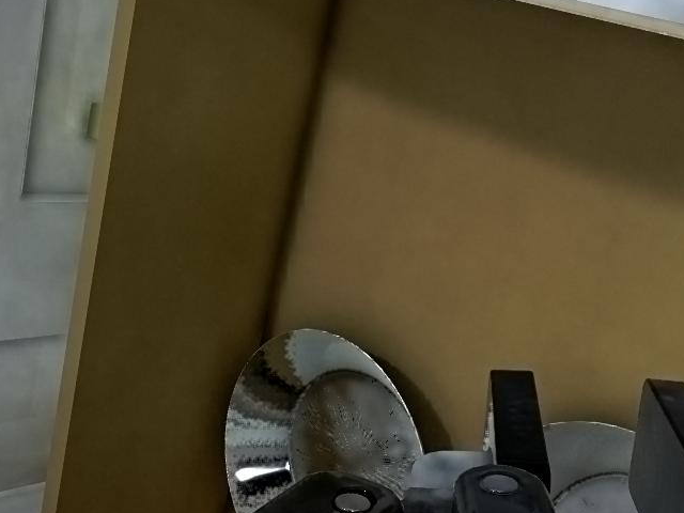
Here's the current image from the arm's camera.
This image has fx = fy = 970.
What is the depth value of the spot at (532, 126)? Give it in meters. Close to 0.381 m.
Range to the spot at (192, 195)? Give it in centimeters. Roughly 43.7 cm.
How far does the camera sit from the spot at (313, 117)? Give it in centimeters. 46.7 cm or so.
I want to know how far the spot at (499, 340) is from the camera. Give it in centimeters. It's about 39.6 cm away.
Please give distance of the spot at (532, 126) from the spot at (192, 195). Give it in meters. Estimated: 0.154 m.
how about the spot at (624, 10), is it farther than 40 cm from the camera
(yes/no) No
